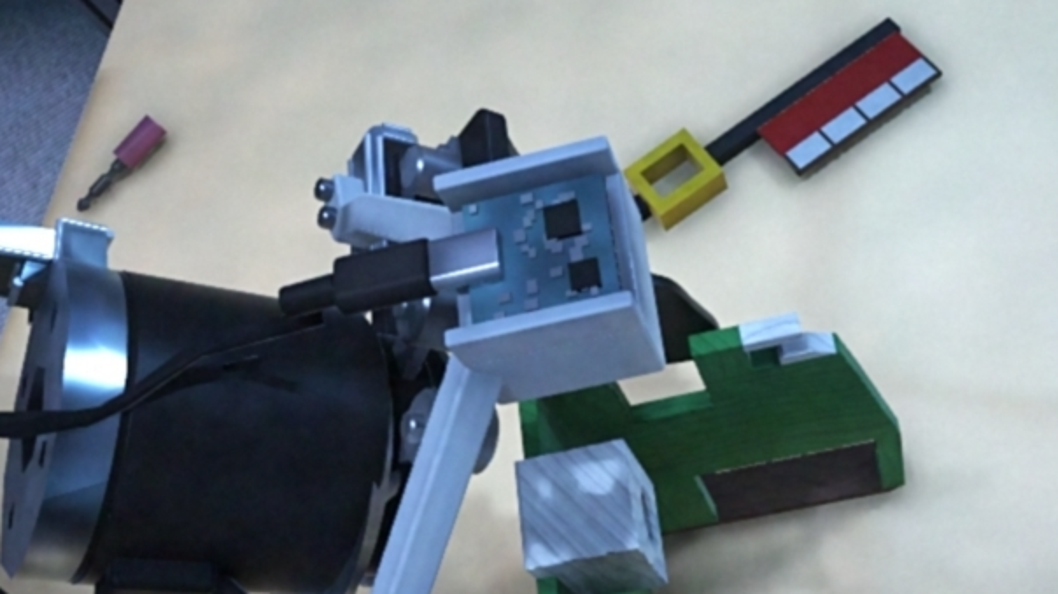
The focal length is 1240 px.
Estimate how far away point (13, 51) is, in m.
1.726
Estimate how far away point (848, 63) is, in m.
0.499
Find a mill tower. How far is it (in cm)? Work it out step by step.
Location: (768, 384)
Opposite edges: (536, 578), (842, 342)
Apparent size = sqrt((842 - 536)^2 + (578 - 342)^2) = 386 px
Physical size ≈ 10.1 cm
Depth = focal length * physical size / apparent size = 1240 * 10.1 / 386 = 32.4 cm
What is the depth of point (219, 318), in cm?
21.9
